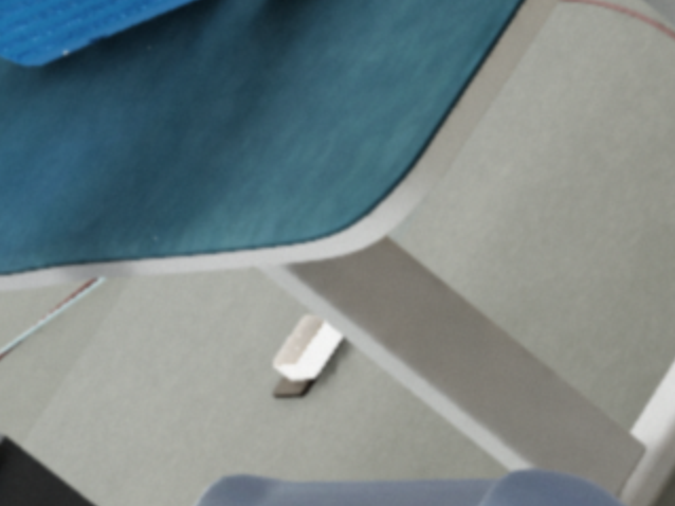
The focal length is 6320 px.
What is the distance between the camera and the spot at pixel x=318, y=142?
About 13.5 ft.

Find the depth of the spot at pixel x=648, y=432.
Roughly 17.8 ft from the viewpoint.

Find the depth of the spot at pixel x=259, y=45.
14.3 ft from the camera.

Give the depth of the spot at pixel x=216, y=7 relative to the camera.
Estimated at 14.7 ft.

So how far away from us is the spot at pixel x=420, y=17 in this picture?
Close to 13.5 ft.

